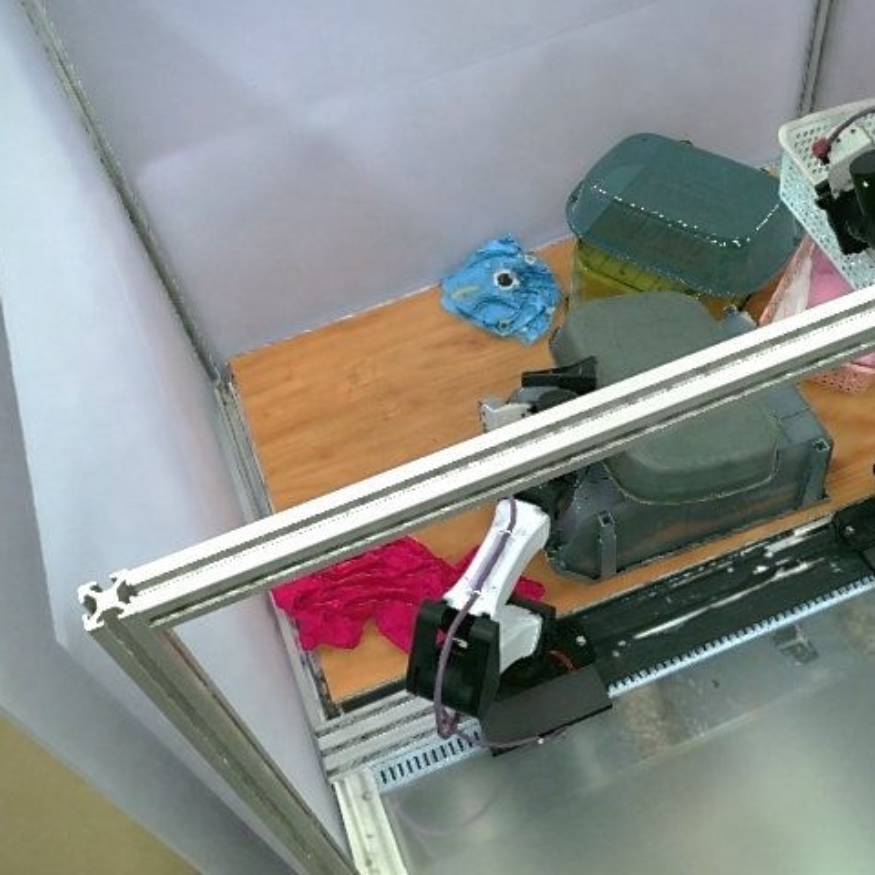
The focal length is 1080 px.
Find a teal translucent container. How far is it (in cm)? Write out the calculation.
Position in the image: (680, 192)
Edge pixels: (585, 176), (792, 254)
Span in pixels = √((792 - 585)² + (254 - 176)²) = 221 px
True span ≈ 35.2 cm
Depth = focal length × true span / span in pixels = 1080 × 35.2 / 221 = 172.0 cm
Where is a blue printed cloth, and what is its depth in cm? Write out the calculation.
Position in the image: (491, 276)
Edge pixels: (470, 322), (546, 265)
Span in pixels = √((546 - 470)² + (322 - 265)²) = 95 px
True span ≈ 17.7 cm
Depth = focal length × true span / span in pixels = 1080 × 17.7 / 95 = 201.2 cm
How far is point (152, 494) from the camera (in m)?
1.05
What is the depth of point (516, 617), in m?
1.38
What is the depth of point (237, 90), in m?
1.59
